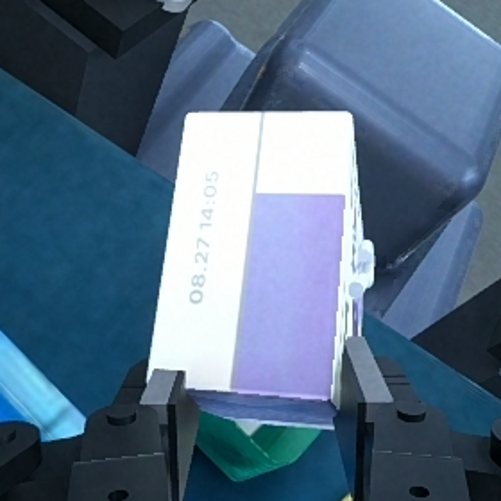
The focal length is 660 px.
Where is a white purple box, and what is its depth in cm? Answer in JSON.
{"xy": [276, 355], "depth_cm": 13.0}
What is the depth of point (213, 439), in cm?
32.1
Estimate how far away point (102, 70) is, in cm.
49.0
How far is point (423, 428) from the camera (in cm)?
10.7
